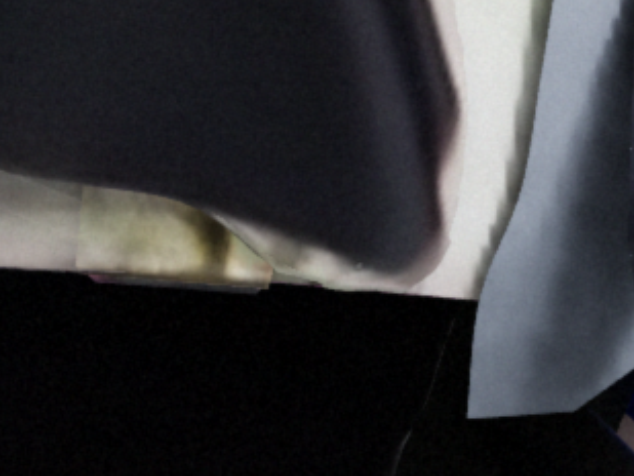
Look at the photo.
Q1. Depth of the spot at pixel (606, 265) from the viewer?
(A) 197mm
(B) 331mm
A1. A

Q2. Range to the spot at pixel (177, 425)?
(A) 84mm
(B) 159mm
(C) 302mm
A2. C

Q3. Which is farther away in this picture, the spot at pixel (193, 159) or the spot at pixel (27, 81)?
(A) the spot at pixel (193, 159)
(B) the spot at pixel (27, 81)
A3. A

Q4. Please identify which of the spot at pixel (431, 323) and the spot at pixel (72, 366) is nearest the camera.
(A) the spot at pixel (72, 366)
(B) the spot at pixel (431, 323)
A4. A

Q5. The spot at pixel (372, 331) is how far from the camera?
(A) 307mm
(B) 151mm
A5. A

